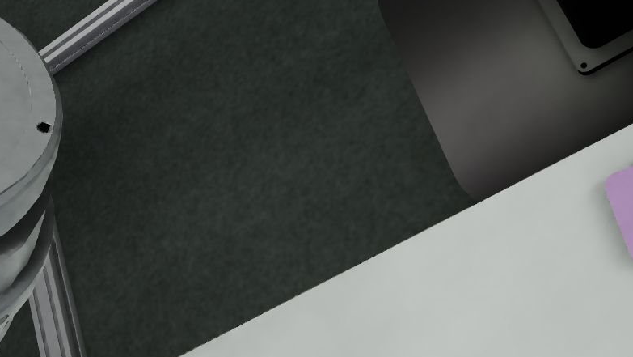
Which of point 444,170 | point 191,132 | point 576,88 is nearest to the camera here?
point 576,88

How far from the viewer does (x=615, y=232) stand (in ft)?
1.288

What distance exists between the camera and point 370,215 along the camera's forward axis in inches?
46.25

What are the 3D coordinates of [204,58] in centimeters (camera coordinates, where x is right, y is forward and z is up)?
(-21.2, 141.7, 22.6)

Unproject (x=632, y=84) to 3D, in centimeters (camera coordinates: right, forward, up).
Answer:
(32.9, 76.3, 9.8)

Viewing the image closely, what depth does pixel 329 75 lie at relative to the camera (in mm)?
1269

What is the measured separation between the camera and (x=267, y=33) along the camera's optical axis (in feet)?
4.442

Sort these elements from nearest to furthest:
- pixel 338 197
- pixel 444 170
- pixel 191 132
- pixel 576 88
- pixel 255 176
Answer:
pixel 576 88
pixel 444 170
pixel 338 197
pixel 255 176
pixel 191 132

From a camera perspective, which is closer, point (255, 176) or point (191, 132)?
point (255, 176)

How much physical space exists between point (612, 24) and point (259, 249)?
2.335 feet

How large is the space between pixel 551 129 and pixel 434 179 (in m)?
0.351

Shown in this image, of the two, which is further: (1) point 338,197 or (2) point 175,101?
(2) point 175,101

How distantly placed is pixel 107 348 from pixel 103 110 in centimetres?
46.8

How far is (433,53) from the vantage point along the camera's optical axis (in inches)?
34.85

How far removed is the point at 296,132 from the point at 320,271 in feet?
0.802

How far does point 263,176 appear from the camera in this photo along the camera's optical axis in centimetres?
129.2

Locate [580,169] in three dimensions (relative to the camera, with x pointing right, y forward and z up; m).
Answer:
(0.146, 0.409, 0.005)

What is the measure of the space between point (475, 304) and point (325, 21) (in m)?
0.943

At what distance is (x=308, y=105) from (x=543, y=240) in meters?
0.892

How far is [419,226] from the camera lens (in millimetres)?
1130

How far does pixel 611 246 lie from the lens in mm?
392

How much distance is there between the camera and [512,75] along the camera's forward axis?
2.723 feet

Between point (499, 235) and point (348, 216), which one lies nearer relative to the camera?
point (499, 235)
